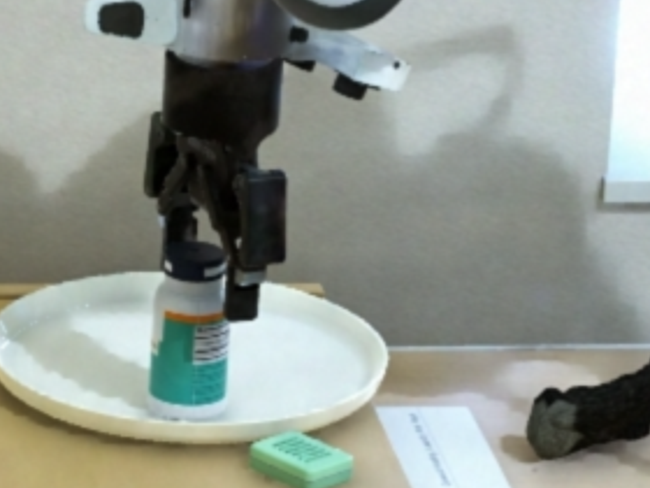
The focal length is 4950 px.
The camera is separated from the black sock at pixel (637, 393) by 3.2 metres.
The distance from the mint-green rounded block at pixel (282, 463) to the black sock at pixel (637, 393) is 0.3 metres.
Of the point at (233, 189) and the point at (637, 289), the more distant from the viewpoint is the point at (637, 289).
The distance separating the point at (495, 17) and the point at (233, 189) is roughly 0.4 metres.
